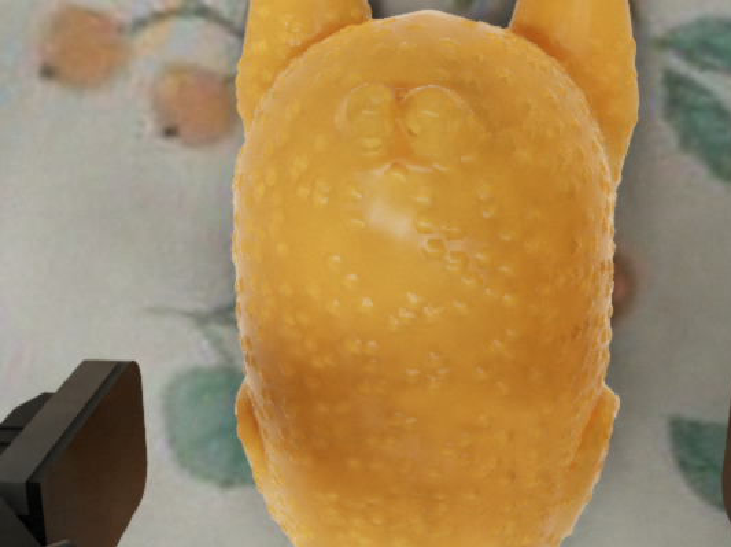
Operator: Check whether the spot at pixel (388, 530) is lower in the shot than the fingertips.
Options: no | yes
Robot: yes
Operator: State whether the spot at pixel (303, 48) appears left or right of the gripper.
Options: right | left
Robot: left
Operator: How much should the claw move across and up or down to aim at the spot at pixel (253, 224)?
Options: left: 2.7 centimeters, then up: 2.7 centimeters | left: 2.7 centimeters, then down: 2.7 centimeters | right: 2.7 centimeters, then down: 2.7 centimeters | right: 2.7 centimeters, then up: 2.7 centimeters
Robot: left: 2.7 centimeters, then up: 2.7 centimeters
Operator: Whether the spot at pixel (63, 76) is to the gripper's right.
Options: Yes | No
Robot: No
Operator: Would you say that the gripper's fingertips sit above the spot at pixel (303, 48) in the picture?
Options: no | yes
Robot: no
